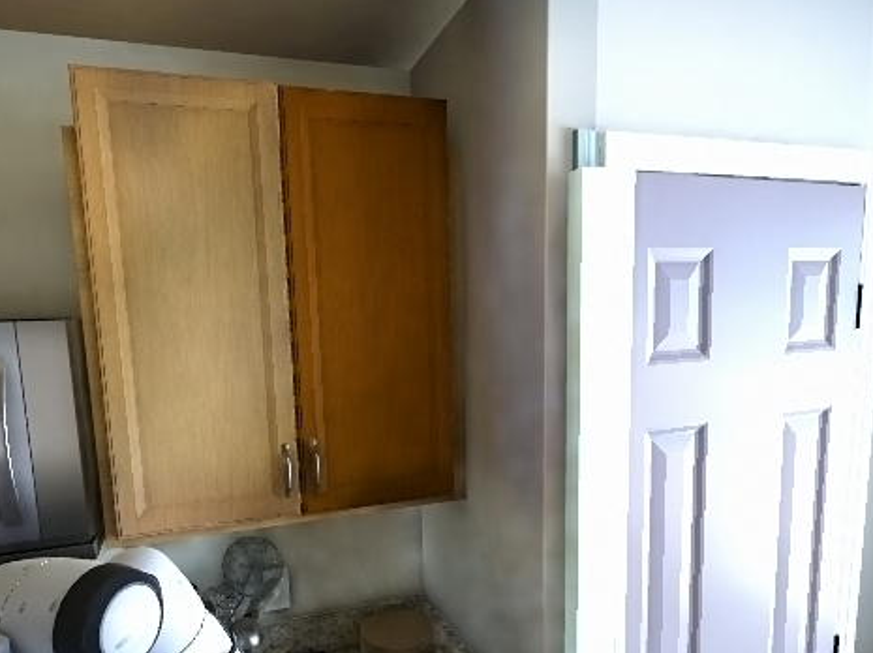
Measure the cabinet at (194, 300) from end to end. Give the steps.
Actual size ≈ 84.0 cm
Edge pixels: (171, 73), (218, 525)
Size in pixels = √((218 − 171)² + (525 − 73)²) = 454 px
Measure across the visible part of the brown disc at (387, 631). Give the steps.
Actual size ≈ 19.6 cm
Edge pixels: (359, 631), (433, 631)
Size in pixels = 433 − 359 = 74 px
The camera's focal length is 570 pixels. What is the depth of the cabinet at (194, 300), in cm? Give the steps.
Distance = focal length × actual size / size in pixels = 570 × 84.0 / 454 = 105.5 cm
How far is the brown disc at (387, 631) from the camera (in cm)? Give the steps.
Distance = focal length × actual size / size in pixels = 570 × 19.6 / 74 = 151.0 cm
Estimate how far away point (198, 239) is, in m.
1.068
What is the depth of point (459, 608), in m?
1.423
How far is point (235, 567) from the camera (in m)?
1.489
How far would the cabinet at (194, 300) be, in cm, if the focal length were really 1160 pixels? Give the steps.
Distance = focal length × actual size / size in pixels = 1160 × 84.0 / 454 = 214.6 cm
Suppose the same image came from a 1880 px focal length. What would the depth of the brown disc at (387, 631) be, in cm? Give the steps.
Distance = focal length × actual size / size in pixels = 1880 × 19.6 / 74 = 497.9 cm
